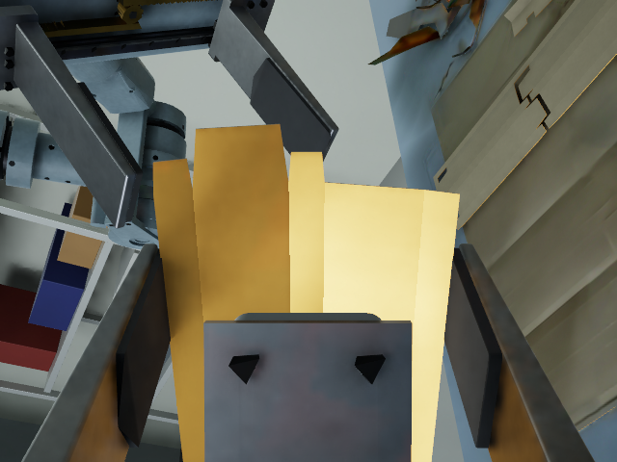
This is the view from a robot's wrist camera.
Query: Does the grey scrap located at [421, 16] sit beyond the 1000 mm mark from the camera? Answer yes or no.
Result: No.
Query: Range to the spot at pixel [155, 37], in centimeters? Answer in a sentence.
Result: Along the camera's viewing axis, the spot at pixel [155, 37] is 34.2 cm out.
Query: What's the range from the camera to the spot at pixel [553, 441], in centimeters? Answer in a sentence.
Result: The depth of the spot at pixel [553, 441] is 13.0 cm.
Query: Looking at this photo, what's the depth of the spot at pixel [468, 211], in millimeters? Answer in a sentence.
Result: The spot at pixel [468, 211] appears at a camera distance of 635 mm.
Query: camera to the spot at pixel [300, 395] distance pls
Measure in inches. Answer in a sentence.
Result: The distance between the lens and the spot at pixel [300, 395] is 3.6 in.
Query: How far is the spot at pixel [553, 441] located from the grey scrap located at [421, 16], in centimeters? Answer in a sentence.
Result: As the crow flies, the spot at pixel [553, 441] to the grey scrap located at [421, 16] is 77.4 cm.
